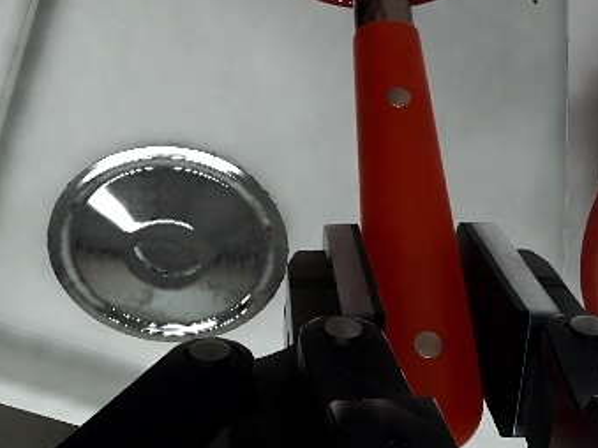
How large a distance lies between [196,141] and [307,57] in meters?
0.054

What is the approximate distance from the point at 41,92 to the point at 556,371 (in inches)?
9.90

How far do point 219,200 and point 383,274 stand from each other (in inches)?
7.97

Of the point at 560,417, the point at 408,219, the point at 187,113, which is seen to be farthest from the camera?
the point at 187,113

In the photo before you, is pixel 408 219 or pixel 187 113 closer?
pixel 408 219

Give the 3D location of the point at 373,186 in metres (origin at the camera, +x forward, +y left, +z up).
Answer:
(0.165, -0.013, 0.007)

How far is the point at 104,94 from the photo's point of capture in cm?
32.7

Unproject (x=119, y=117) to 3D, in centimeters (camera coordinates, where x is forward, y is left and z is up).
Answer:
(33.2, 6.7, 4.0)

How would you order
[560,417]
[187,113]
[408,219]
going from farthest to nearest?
[187,113], [408,219], [560,417]

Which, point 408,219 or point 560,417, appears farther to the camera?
point 408,219

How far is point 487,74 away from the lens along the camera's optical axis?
1.080ft

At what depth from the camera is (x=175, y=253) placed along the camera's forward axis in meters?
0.361

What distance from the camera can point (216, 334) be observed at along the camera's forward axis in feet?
1.281

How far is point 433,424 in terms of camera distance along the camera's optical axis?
0.098m

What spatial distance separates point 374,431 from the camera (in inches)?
3.80

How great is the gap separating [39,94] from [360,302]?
225 millimetres

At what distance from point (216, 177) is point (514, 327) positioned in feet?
0.735

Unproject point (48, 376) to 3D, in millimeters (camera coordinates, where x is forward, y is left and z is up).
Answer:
(383, 108, -66)

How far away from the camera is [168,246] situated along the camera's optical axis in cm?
35.9

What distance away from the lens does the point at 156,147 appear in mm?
337

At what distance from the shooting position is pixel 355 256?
15.0cm
